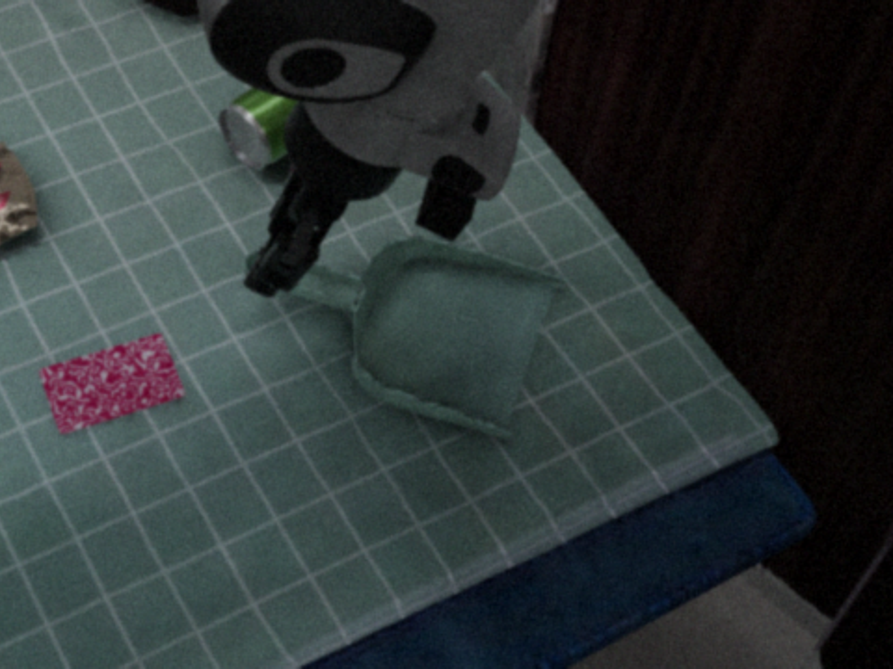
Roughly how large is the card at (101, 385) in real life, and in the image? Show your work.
Physical size ≈ 8.6 cm
Edge pixels: (48, 402), (172, 363)
Size in pixels = √((172 − 48)² + (402 − 363)²) = 130 px
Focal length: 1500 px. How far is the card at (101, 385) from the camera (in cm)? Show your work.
Distance = focal length × physical size ÷ size in pixels = 1500 × 8.6 ÷ 130 = 99.2 cm
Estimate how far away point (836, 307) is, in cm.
130.0
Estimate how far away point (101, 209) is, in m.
1.099
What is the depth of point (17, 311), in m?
1.041
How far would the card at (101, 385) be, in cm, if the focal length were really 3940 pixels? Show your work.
Distance = focal length × physical size ÷ size in pixels = 3940 × 8.6 ÷ 130 = 260.6 cm
